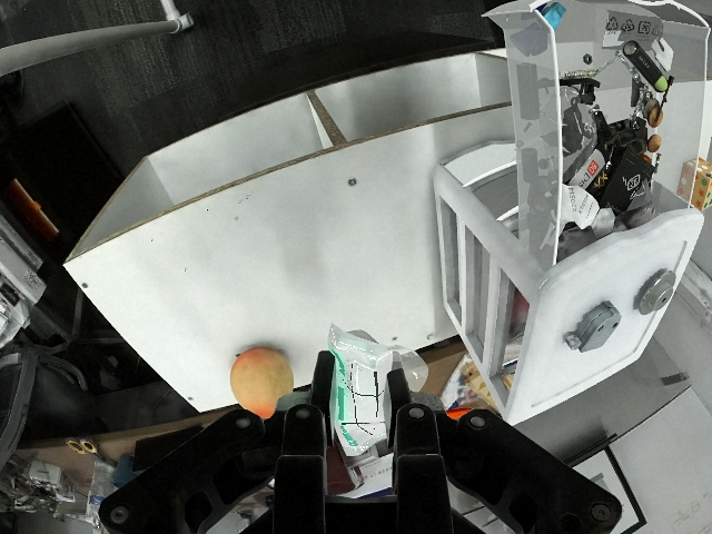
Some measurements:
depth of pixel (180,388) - 429 millimetres
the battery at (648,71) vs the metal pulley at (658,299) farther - the metal pulley
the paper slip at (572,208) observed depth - 191 millimetres
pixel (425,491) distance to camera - 70 millimetres
